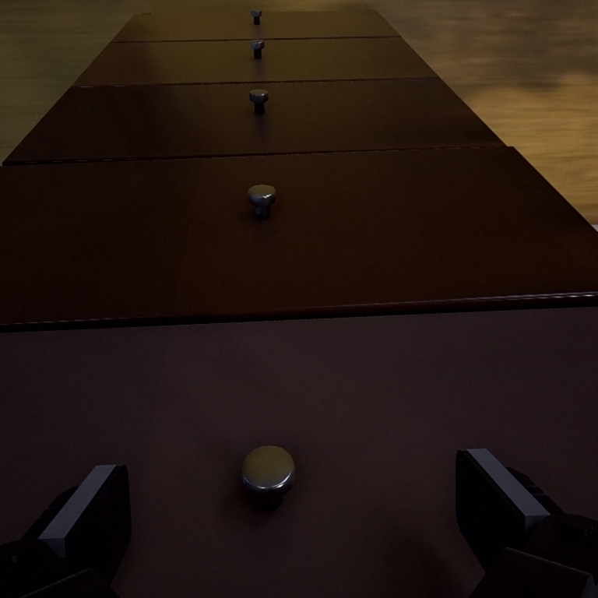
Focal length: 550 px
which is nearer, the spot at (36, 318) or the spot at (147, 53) The spot at (36, 318)
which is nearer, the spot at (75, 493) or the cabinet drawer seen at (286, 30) The spot at (75, 493)
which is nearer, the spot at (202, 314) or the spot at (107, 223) The spot at (202, 314)
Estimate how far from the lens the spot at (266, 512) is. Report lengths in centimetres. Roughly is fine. 17cm
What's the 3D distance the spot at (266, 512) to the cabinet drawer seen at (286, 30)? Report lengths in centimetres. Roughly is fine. 67cm
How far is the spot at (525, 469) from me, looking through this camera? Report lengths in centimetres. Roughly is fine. 18cm
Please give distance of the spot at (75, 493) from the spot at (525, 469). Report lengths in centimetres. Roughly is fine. 13cm
